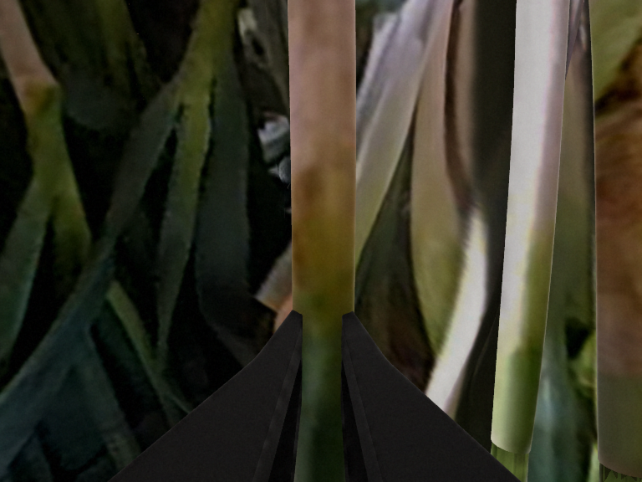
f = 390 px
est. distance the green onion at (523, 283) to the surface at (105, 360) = 21.4 centimeters
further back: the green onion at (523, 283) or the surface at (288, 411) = the green onion at (523, 283)
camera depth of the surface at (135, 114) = 21.8 centimeters
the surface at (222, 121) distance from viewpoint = 23.0 centimeters
